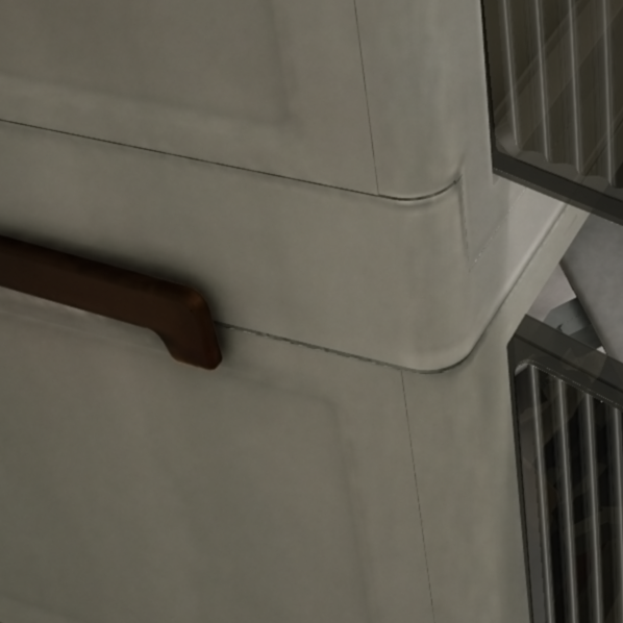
What's the depth to the spot at pixel [135, 478], in centimetres? No need to be exact. Format: JSON
Answer:
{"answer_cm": 67}
How far does the camera sit from the spot at pixel [96, 191], in centimetres? No need to be exact. Format: JSON
Answer:
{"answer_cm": 58}
What's the distance from my viewpoint to the spot at pixel [17, 124], in centimetres? No need to be exact. Format: JSON
Answer:
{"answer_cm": 57}
Can you tell how far the spot at pixel [41, 91] is from the camera, in centimetres? No need to be exact. Format: JSON
Answer:
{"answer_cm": 56}
Now find how far the spot at pixel [41, 91] is from the spot at pixel [135, 478]. I need it in centimetres. No need to be exact. Format: JSON
Answer:
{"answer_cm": 17}
What's the range from the camera to the spot at pixel [277, 450], in centimetres? No need to be exact. Format: JSON
Answer:
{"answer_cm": 62}
Quick one: depth of the spot at pixel [56, 517], in centimetres? No need to be exact. Format: JSON
Answer:
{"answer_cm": 71}
Camera distance of the spot at pixel [258, 369], in centimetres? No need to be exact. Format: JSON
Answer:
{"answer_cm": 59}
